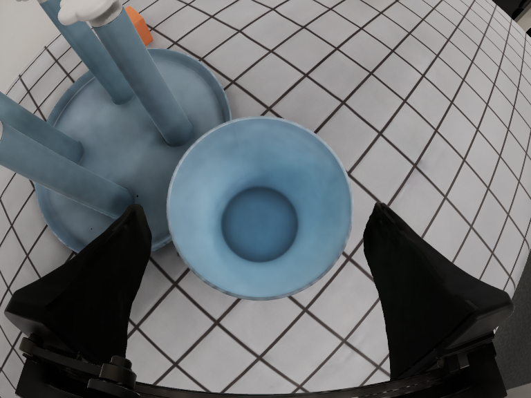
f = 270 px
Input: Please check if the blue cup located at (292, 206)'s width goes beyond 1 in. (yes/no)
Output: Yes
Input: Say the depth of the blue cup located at (292, 206). A rough figure will do.
Output: 7 in.
